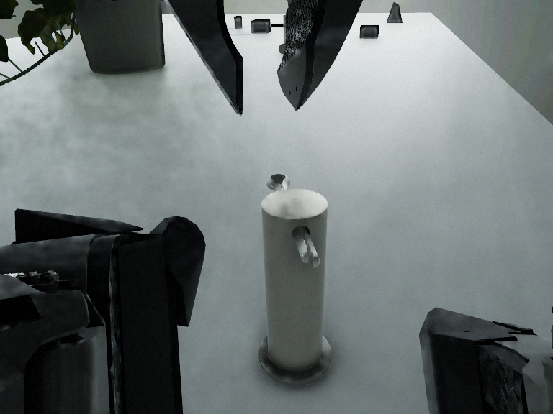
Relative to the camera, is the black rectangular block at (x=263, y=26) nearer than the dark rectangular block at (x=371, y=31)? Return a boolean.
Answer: false
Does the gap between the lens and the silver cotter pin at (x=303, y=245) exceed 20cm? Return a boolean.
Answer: false
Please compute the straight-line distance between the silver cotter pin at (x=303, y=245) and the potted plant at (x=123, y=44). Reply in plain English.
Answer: It's about 63.3cm.
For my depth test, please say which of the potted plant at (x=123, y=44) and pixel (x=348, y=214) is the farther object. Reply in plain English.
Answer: The potted plant at (x=123, y=44) is the more distant one.
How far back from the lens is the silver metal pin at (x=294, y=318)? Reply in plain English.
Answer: Roughly 13.4cm.
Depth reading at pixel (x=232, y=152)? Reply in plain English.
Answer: Its depth is about 34.6cm.
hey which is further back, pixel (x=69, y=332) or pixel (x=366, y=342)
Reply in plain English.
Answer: The farther one is pixel (x=366, y=342).
